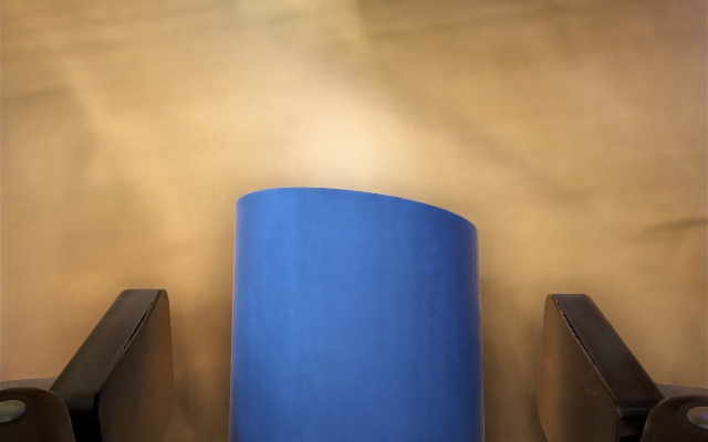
- Please report the distance between the lens and the spot at (242, 128).
1. 6.9 cm 2. 15.0 cm
- 2
- Which direction and how far sideways to align the fingertips with the spot at (498, 10)?
1. 2.7 cm to the left 2. 2.7 cm to the right
- 2
- Measure the sideways offset of the spot at (242, 128) from the jaws.
1. 2.0 cm to the right 2. 2.0 cm to the left
- 2
- How much approach distance remains between the fingertips and the spot at (381, 185)?
- 1.9 cm
- Where do I need to move, side to side and up and down, to be pointing at the spot at (381, 185)?
1. 0.5 cm to the right, 2.1 cm up 2. 0.5 cm to the right, 2.1 cm down
- 1
- the depth at the spot at (498, 10)?
1. 15.4 cm 2. 7.7 cm 3. 21.7 cm 4. 10.9 cm
- 1
